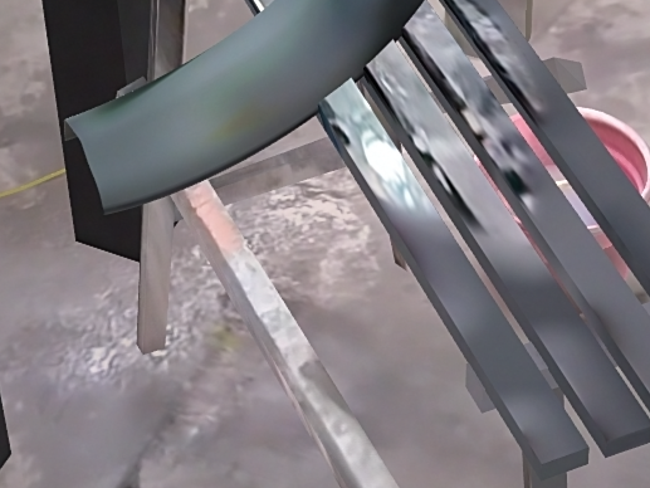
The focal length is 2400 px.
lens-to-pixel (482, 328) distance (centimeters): 251
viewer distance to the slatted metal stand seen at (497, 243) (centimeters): 260
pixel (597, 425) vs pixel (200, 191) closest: pixel (597, 425)
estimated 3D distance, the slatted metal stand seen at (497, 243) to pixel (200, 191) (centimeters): 73
